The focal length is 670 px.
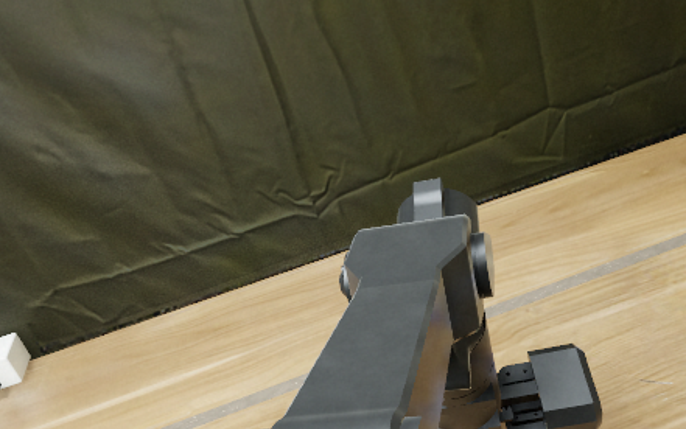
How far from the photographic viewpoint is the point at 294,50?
0.930 metres

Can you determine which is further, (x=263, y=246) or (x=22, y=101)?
(x=263, y=246)

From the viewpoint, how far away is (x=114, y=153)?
92.7cm

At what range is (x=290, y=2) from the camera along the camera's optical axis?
0.903 metres

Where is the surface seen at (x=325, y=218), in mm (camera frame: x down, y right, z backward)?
(7, -26, -1044)

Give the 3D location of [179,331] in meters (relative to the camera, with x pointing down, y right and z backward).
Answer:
(0.170, -0.236, -0.972)

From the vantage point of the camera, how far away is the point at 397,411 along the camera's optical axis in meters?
0.182

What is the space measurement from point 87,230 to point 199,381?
0.280 meters

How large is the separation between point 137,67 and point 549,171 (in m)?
0.661

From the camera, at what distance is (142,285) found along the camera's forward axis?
1015 mm

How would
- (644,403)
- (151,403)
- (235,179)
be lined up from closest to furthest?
(644,403)
(151,403)
(235,179)

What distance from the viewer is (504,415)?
1.520ft

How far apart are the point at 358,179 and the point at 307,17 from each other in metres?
0.251

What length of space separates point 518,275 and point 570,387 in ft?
1.412

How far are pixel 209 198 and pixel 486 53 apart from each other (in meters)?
0.462

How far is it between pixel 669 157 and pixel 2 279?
3.318 ft

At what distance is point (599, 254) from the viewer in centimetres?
86.7

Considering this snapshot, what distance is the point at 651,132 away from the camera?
1128 millimetres

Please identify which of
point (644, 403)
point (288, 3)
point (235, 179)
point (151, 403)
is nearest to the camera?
point (644, 403)

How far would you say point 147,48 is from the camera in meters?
0.883

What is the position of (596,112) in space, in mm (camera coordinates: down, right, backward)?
(-166, 415, -1083)

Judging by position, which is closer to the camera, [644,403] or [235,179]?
[644,403]

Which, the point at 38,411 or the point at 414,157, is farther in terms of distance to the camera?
the point at 414,157
